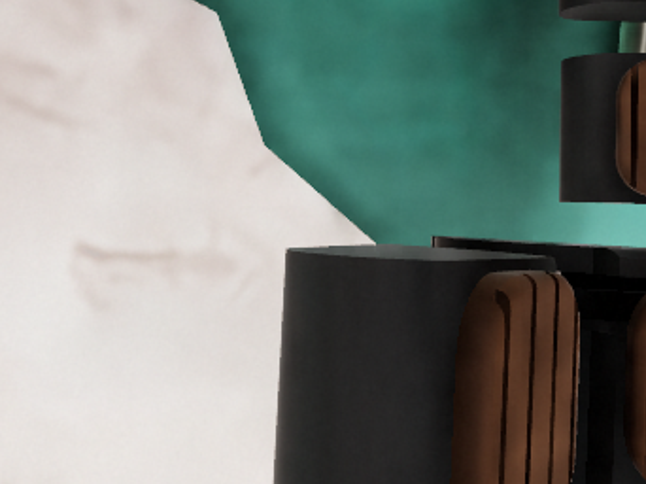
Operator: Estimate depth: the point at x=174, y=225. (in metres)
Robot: 0.092 metres
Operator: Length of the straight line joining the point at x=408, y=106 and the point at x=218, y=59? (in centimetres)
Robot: 3.2 centimetres
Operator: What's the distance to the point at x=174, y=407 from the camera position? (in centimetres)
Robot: 9.8 centimetres
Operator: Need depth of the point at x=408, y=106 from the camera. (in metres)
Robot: 0.111 metres
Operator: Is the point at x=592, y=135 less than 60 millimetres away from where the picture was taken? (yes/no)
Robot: No
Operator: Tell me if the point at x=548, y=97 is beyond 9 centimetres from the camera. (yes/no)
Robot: Yes
